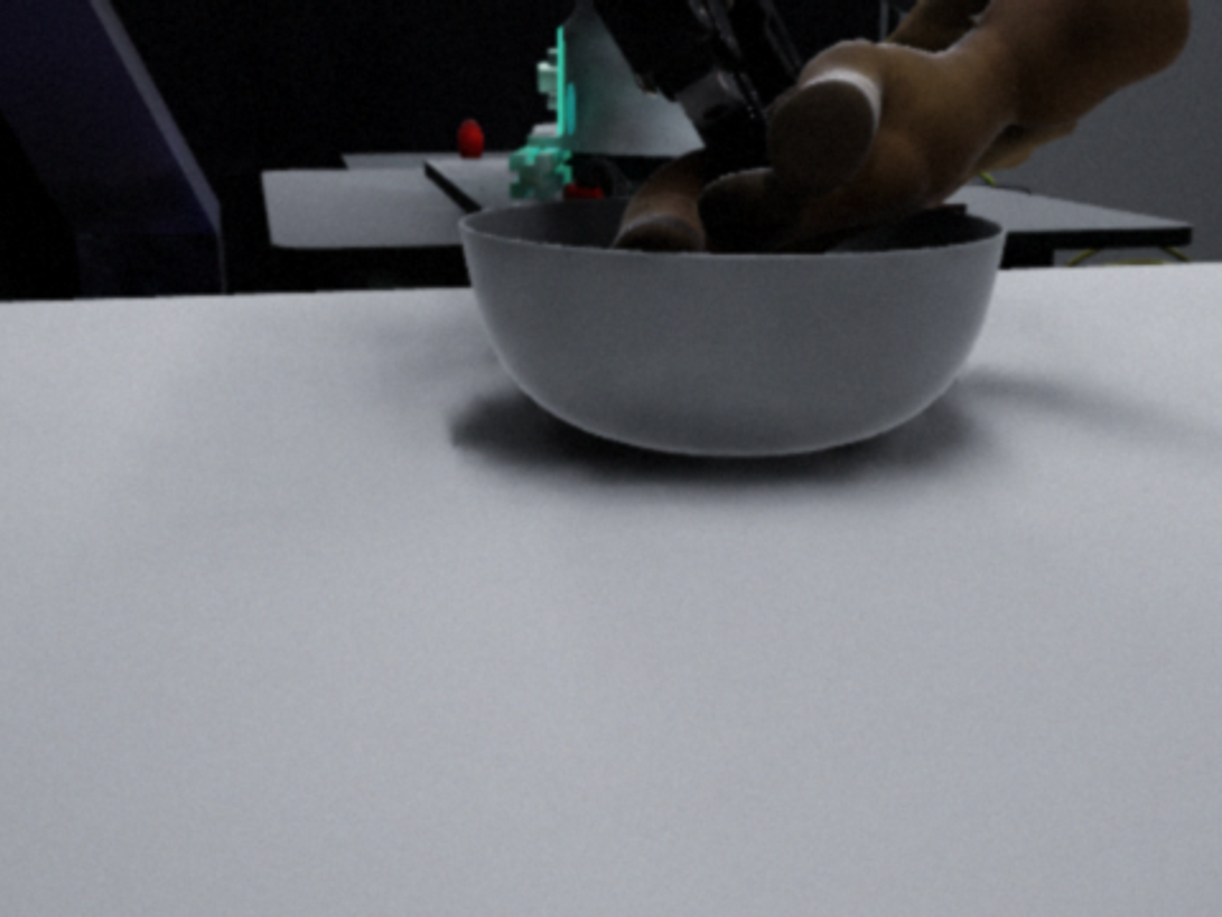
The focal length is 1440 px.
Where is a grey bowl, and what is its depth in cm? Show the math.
Location: (782, 327)
Endpoints: (481, 318), (977, 338)
Apparent size = √((977 − 481)² + (338 − 318)²) = 496 px
Physical size ≈ 14.4 cm
Distance = focal length × physical size ÷ apparent size = 1440 × 14.4 ÷ 496 = 41.8 cm
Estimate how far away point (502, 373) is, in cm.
54.3
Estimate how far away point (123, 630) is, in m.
0.298
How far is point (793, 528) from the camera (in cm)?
36.8
